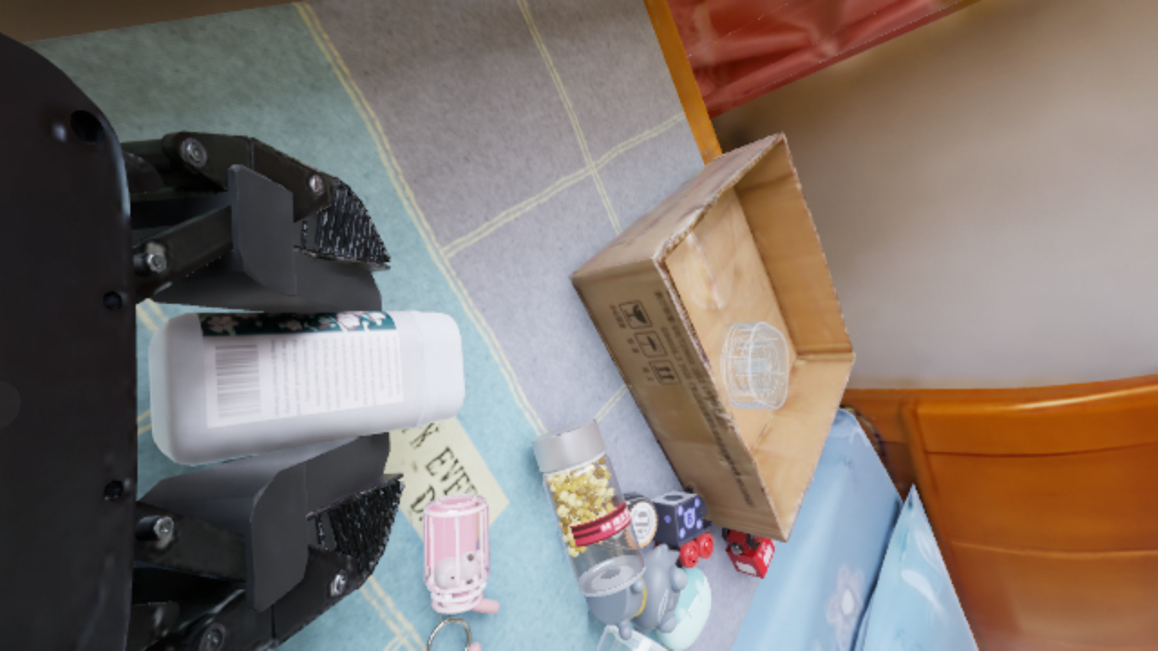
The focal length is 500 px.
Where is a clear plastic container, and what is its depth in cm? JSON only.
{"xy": [753, 366], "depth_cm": 41.7}
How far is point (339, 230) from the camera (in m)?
0.146
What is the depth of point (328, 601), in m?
0.125
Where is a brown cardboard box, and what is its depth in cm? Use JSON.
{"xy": [728, 239], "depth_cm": 47.8}
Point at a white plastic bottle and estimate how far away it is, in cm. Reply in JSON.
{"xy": [277, 389], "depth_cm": 13.9}
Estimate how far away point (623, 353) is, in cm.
35.9
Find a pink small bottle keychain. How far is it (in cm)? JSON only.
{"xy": [453, 541], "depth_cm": 24.2}
